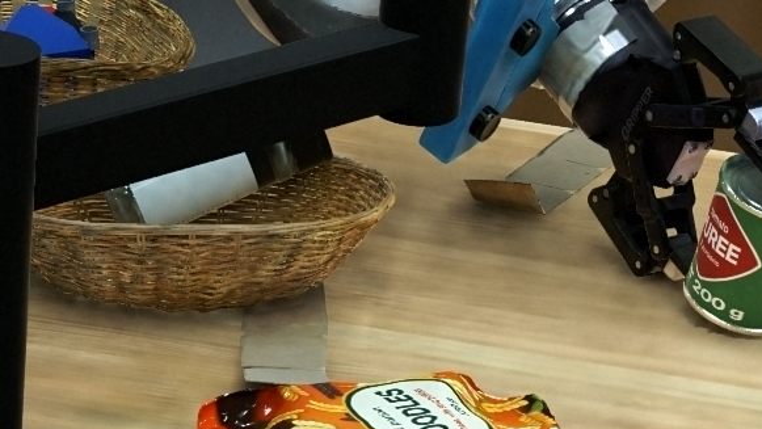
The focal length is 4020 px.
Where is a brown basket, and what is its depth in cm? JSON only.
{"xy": [270, 273], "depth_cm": 211.3}
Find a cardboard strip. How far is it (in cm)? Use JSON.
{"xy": [568, 160], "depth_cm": 239.6}
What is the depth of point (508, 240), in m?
2.270
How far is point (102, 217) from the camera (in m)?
2.211
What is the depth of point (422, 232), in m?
2.271
